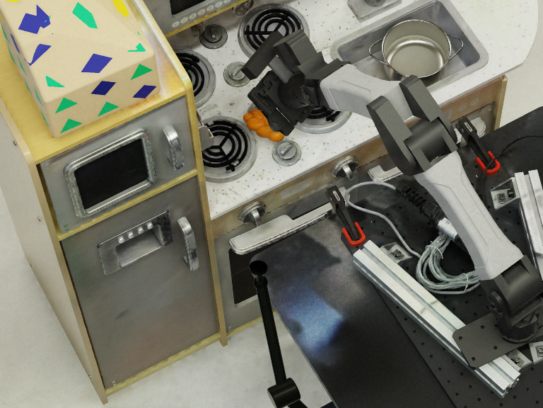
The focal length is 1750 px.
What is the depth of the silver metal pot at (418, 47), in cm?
327.5
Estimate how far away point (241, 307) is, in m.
3.498
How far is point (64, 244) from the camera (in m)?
2.917
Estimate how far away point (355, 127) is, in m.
3.170
